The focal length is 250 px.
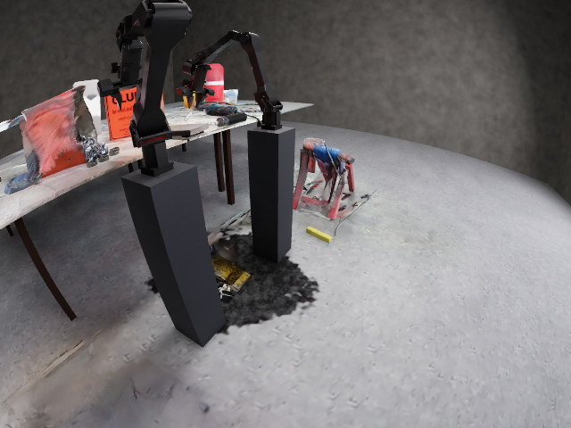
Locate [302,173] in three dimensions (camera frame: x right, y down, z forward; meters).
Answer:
(0.100, -0.247, 1.525)

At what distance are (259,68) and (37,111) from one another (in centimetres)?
78.4

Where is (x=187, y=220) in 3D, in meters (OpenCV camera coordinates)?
(-0.242, 0.017, 0.597)

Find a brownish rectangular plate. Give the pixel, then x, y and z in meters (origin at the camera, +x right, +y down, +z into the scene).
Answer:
[178,130], at (-0.381, -0.298, 0.819)

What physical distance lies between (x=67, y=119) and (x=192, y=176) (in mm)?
458

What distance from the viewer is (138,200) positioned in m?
0.52

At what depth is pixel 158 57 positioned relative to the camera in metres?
0.35

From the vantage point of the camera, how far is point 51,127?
48.8 centimetres

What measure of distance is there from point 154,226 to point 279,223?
0.62 m

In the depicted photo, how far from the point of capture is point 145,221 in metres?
0.55

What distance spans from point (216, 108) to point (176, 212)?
0.96 metres

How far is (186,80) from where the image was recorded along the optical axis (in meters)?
1.00

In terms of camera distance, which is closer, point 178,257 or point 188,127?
point 178,257

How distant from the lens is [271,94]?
895 mm

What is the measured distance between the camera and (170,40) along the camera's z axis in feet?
1.09

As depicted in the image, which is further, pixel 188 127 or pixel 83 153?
pixel 188 127

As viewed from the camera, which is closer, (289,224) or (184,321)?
(184,321)

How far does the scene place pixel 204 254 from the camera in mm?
688
